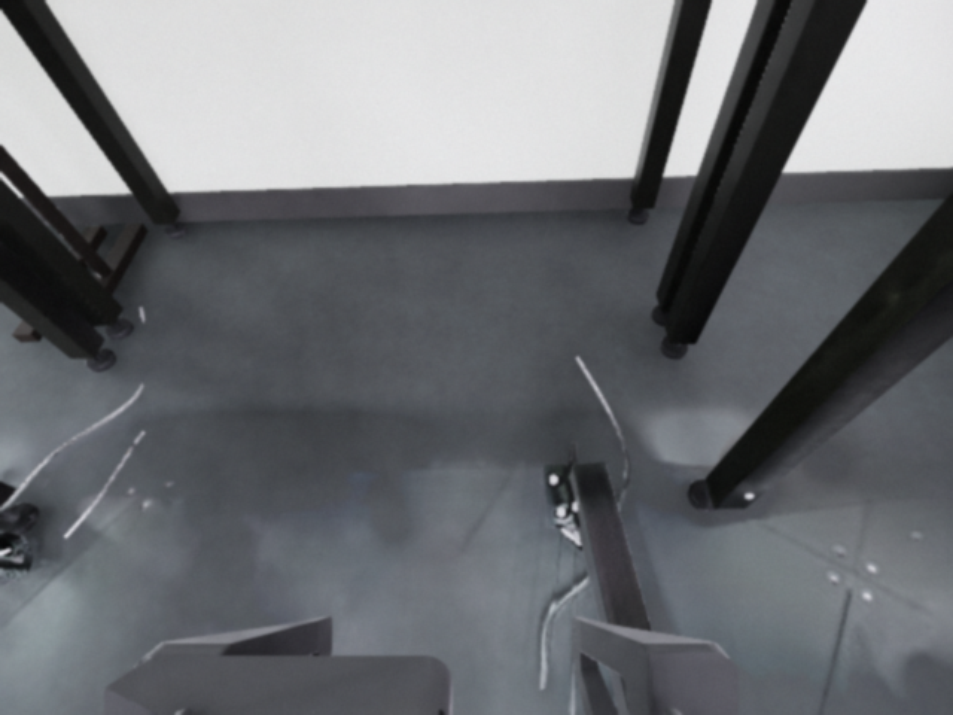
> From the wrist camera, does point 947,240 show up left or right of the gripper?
From what I can see, right.
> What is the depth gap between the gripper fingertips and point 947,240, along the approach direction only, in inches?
5.3 inches forward.
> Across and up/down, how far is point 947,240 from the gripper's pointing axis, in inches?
Move the gripper 12.8 inches right and 7.4 inches up.
